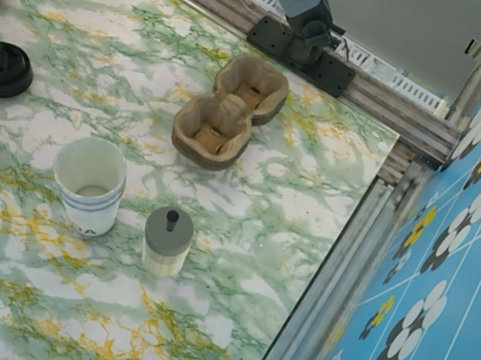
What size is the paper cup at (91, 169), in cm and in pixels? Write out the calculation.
True span ≈ 8.8 cm
Edge pixels: (53, 169), (126, 169)
Span in the image = 126 − 53 = 73 px
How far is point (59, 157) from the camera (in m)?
0.689
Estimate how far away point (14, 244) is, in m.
0.777
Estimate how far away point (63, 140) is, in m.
0.859
